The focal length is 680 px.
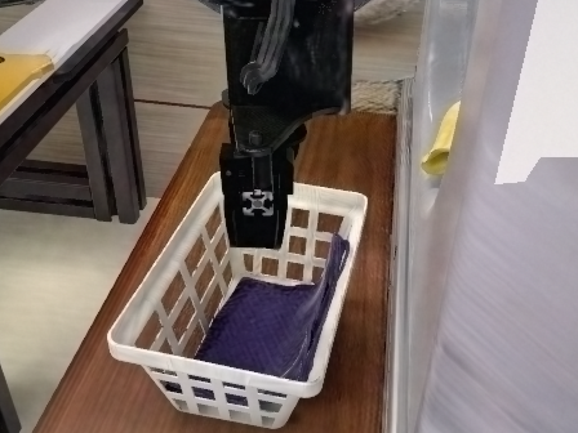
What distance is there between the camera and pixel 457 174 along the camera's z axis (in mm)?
218

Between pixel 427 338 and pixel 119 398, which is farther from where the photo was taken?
pixel 119 398

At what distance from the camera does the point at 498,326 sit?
223 millimetres

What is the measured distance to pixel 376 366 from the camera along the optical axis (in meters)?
0.387

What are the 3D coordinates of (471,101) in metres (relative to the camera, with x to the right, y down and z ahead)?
(0.056, -0.035, 0.202)

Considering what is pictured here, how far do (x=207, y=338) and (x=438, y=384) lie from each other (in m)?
0.179

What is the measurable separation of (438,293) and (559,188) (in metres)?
0.067

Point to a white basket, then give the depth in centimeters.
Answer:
[118,342], 32.7 centimeters

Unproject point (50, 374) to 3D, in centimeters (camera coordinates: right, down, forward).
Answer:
(-18.0, 12.1, 55.0)

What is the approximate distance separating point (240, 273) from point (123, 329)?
0.124m

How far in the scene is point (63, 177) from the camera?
692 mm

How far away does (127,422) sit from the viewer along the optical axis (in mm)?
360

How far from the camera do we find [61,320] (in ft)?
1.953

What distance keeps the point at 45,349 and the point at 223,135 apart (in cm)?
22.2

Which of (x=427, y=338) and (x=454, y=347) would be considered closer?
(x=454, y=347)

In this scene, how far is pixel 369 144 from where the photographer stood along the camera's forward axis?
0.581 meters

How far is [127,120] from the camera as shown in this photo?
643 mm

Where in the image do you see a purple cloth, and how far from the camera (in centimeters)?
(266,317), 40.5 centimeters

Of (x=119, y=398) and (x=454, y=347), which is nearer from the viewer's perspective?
(x=454, y=347)
